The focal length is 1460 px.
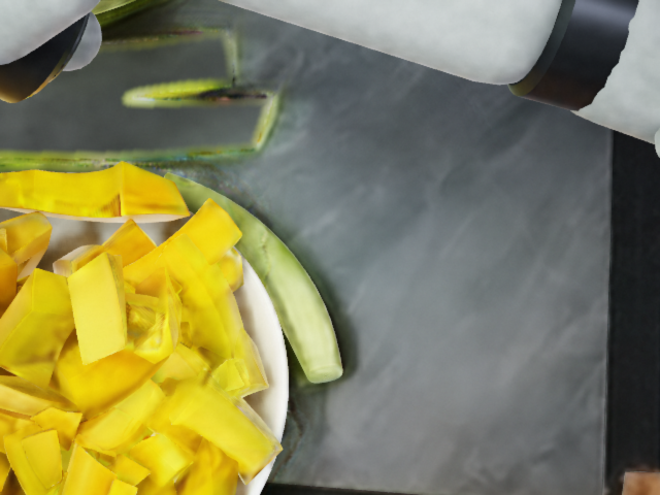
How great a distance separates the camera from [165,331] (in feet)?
1.886

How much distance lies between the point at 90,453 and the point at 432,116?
9.42 inches

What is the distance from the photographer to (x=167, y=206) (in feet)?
2.038

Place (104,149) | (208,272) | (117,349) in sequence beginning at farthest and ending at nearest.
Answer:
(104,149) → (208,272) → (117,349)

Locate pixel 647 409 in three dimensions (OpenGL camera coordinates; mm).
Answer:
(137, -70, -631)

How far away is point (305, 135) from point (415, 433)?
0.159 m

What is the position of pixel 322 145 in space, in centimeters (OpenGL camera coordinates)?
(-0.4, 4.9, -69.9)

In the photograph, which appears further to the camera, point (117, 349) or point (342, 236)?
point (342, 236)

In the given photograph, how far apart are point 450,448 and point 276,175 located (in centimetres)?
15.7

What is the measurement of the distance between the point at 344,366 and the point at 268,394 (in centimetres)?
4.8

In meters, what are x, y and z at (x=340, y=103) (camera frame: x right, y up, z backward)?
(0.005, 0.070, -0.709)

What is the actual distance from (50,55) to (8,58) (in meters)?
0.014

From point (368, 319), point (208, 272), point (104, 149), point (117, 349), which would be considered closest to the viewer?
point (117, 349)

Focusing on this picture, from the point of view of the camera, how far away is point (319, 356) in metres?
0.628

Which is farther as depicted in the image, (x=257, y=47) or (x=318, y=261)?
(x=257, y=47)

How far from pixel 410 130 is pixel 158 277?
0.525 ft

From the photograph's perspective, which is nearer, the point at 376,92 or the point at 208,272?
the point at 208,272

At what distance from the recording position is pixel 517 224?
2.212 feet

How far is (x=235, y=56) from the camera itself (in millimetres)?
724

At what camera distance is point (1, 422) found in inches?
22.60

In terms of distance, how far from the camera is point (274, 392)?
61.3 centimetres

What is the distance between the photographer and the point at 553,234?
2.201ft

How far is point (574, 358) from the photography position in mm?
644
